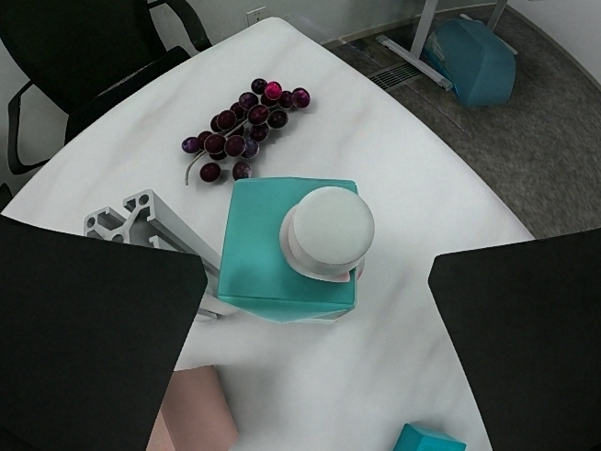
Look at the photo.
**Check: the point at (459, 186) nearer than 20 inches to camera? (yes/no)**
yes

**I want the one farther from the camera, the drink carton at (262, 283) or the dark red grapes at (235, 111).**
dark red grapes

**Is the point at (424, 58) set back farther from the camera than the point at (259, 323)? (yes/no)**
yes

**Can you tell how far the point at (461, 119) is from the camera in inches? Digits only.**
46.5

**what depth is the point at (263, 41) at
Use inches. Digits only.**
13.6

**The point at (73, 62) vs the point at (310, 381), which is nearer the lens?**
point at (310, 381)

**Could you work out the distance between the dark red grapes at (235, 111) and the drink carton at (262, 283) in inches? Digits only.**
8.8

